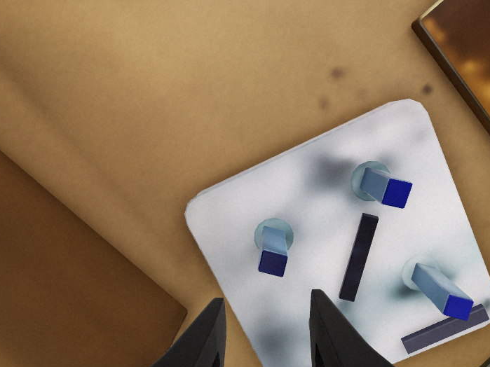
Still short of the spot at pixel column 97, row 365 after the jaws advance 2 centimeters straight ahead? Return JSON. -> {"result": true}
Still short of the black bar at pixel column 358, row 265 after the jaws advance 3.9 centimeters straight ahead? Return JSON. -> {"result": true}
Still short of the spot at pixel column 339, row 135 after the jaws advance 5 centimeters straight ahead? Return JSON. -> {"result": true}
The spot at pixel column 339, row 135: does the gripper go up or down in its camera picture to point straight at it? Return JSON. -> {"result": "up"}
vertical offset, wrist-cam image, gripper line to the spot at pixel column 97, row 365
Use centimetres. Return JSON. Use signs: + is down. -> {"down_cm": 6.7}
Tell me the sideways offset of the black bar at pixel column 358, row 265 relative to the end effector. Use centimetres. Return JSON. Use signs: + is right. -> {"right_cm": 5.0}
